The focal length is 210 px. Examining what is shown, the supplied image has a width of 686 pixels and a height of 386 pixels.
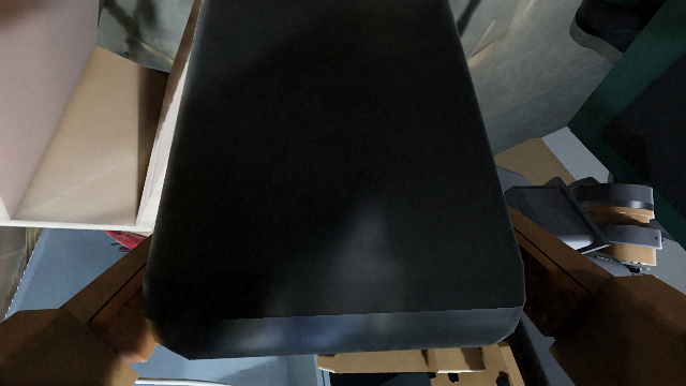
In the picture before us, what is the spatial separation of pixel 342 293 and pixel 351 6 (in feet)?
0.168

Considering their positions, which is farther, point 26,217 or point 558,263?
point 26,217

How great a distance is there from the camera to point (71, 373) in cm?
3.0

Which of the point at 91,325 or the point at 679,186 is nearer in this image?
the point at 91,325

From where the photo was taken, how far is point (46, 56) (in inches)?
7.28

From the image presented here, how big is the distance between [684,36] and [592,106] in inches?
4.65

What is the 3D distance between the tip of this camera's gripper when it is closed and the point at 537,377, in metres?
0.092

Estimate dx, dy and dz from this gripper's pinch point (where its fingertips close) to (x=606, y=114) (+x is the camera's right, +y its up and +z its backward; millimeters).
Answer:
(356, 113, -223)

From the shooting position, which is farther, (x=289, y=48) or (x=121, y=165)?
(x=121, y=165)

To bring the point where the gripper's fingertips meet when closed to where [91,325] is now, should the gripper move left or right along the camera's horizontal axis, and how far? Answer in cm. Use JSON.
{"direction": "left", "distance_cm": 3.7}

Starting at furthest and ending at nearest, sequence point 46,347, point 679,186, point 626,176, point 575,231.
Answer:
1. point 626,176
2. point 679,186
3. point 575,231
4. point 46,347

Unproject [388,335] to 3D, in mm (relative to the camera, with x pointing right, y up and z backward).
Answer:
(6, -19, -28)

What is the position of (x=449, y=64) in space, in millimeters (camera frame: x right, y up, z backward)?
(19, 23, -38)

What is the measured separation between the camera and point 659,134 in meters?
0.238

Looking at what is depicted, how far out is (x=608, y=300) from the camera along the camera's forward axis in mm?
32

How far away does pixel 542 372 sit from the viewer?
75 mm

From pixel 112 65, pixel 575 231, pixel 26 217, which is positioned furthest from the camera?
pixel 112 65

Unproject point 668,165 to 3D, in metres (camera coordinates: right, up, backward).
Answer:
(0.368, 0.031, -0.243)

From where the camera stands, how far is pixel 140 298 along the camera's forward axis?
0.124 ft

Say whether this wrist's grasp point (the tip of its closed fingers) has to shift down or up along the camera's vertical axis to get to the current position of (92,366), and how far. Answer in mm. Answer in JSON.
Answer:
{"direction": "down", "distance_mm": 20}

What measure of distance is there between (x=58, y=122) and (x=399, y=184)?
419 millimetres

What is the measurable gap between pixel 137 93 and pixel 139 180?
0.152 metres

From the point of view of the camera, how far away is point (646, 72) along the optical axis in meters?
0.230

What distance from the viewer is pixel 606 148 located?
1.013ft

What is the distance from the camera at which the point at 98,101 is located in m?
0.291

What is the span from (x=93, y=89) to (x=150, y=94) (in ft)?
0.205

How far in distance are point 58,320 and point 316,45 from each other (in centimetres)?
5.6
